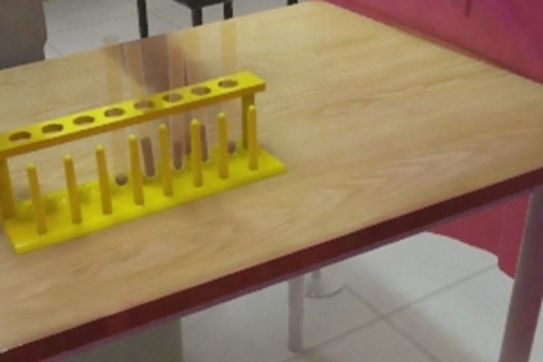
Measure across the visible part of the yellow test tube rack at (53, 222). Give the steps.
Real size ≈ 10.2 cm
Edges: (122, 115), (147, 216)
Apparent size = √((147 - 122)² + (216 - 115)²) = 104 px
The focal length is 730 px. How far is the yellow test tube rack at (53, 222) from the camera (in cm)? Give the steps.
Depth = focal length × real size / apparent size = 730 × 10.2 / 104 = 71.6 cm
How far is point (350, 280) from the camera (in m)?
1.766
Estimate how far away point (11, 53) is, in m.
1.137
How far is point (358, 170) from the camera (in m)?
0.770
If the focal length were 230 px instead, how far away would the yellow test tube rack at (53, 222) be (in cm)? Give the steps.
Depth = focal length × real size / apparent size = 230 × 10.2 / 104 = 22.6 cm
